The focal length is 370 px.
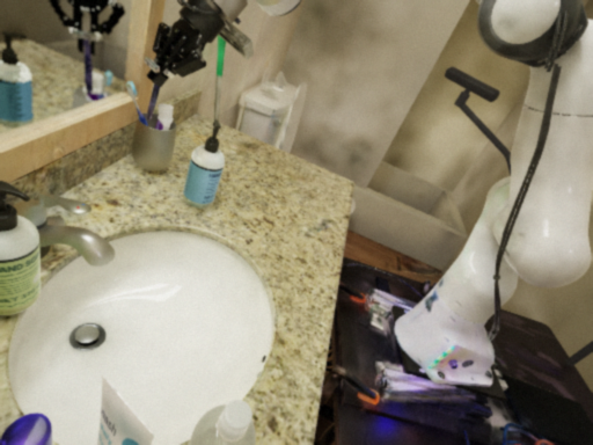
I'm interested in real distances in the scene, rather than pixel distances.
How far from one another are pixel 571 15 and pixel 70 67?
2.270ft

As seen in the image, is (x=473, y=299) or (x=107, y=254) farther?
(x=473, y=299)

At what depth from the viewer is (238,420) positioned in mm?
314

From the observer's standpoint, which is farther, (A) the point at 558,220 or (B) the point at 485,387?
(B) the point at 485,387

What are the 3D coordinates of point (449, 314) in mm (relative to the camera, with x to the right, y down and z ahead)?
(287, 172, 691)

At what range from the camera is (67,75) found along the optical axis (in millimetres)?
592

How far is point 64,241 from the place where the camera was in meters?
0.515

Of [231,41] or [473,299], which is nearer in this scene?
[473,299]

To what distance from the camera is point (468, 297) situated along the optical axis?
2.165ft

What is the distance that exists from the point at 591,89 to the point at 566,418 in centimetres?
75.1

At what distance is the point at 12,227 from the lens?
1.388ft

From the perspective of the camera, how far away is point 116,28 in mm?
657

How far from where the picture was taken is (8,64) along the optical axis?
48.2 cm

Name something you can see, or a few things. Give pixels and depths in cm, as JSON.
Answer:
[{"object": "grey metal cup", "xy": [156, 154], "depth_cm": 80.1}, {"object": "tap handle", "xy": [36, 216], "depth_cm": 51.4}, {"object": "blue soap bottle", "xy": [203, 172], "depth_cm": 73.6}, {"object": "white squeeze tube", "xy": [126, 431], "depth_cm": 27.4}, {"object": "toilet lid", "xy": [295, 101], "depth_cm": 180.3}]

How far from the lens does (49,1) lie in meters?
0.502

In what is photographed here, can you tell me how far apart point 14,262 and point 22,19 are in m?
0.312

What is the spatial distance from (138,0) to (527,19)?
641 mm

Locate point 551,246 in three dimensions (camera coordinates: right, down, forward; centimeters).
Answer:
(35.1, 3.3, 50.8)
